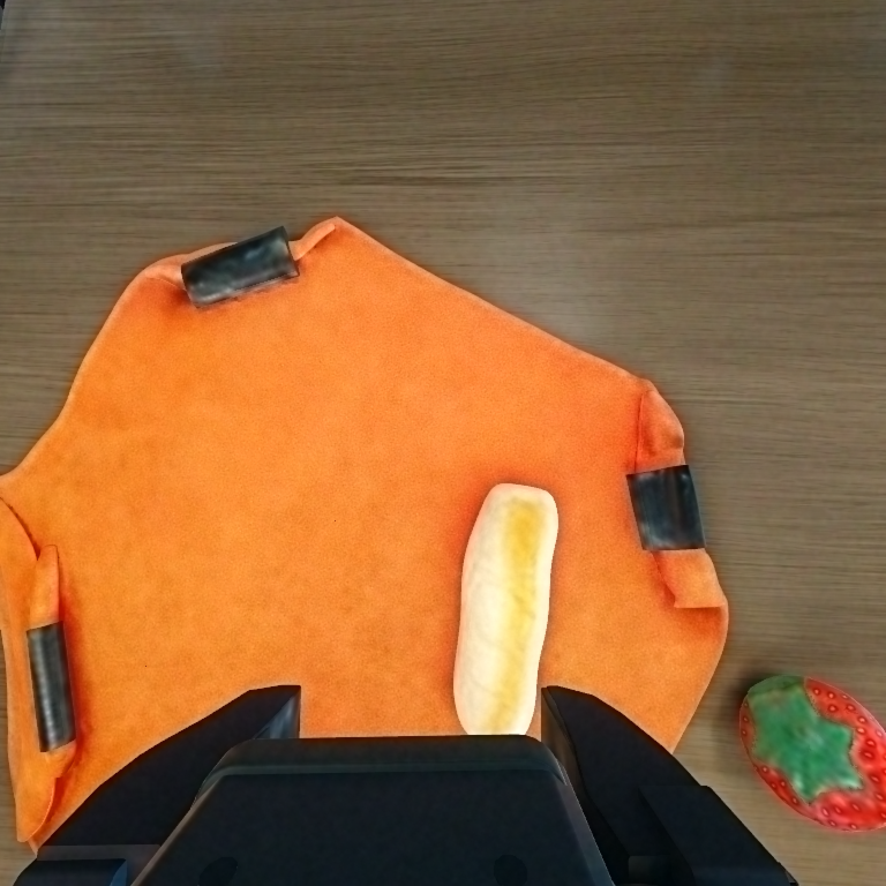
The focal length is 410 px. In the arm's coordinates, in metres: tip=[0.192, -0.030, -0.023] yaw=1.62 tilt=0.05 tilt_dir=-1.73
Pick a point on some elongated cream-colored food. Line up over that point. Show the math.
Elongated cream-colored food: pixel (517, 525)
Going straight down, the gripper lands at: (440, 621)
Gap right in the picture ≈ 0.030 m
Gap up in the picture ≈ 0.041 m
Picture right, in the arm's axes = (cos(yaw), sin(yaw)) = (cos(1.62), sin(1.62)) = (-0.049, 0.999)
Picture up, in the arm's axes = (-sin(yaw), cos(yaw)) = (-0.999, -0.049)
Move = gap right × picture right + gap up × picture up = 0.030 × (-0.049, 0.999) + 0.041 × (-0.999, -0.049) = (-0.042, 0.028) m
Goal = tip + move = (0.192, -0.030) + (-0.042, 0.028) = (0.150, -0.002) m
Length of the move = √((-0.042)² + 0.028²) = 0.050 m
Lined up before the move (within 0.02 m)? 0.050 ≥ 0.02, so no
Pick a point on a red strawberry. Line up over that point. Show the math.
Red strawberry: pixel (823, 740)
Going straight down, the gripper lands at: (440, 621)
Gap right in the picture ≈ 0.125 m
Gap up in the picture ≈ -0.025 m
Picture right, in the arm's axes = (cos(yaw), sin(yaw)) = (cos(1.62), sin(1.62)) = (-0.049, 0.999)
Picture up, in the arm's axes = (-sin(yaw), cos(yaw)) = (-0.999, -0.049)
Move = gap right × picture right + gap up × picture up = 0.125 × (-0.049, 0.999) + (-0.025) × (-0.999, -0.049) = (0.019, 0.126) m
Goal = tip + move = (0.192, -0.030) + (0.019, 0.126) = (0.211, 0.096) m
Length of the move = √(0.019² + 0.126²) = 0.127 m
Lined up before the move (within 0.02 m)? 0.127 ≥ 0.02, so no
